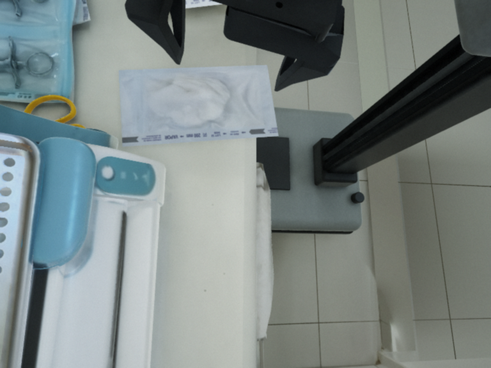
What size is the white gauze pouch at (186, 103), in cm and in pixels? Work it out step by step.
True span: about 18.0 cm
Opposite edges: (120, 108), (272, 98)
Span in pixels = sqrt((272 - 120)^2 + (108 - 98)^2) = 152 px
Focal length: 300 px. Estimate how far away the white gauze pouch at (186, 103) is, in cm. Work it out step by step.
Distance = focal length * true span / span in pixels = 300 * 18.0 / 152 = 35.5 cm
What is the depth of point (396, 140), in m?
0.705
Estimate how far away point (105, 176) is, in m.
0.226
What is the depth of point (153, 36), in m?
0.195
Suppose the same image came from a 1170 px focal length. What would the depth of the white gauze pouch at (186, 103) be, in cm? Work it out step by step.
Distance = focal length * true span / span in pixels = 1170 * 18.0 / 152 = 138.6 cm
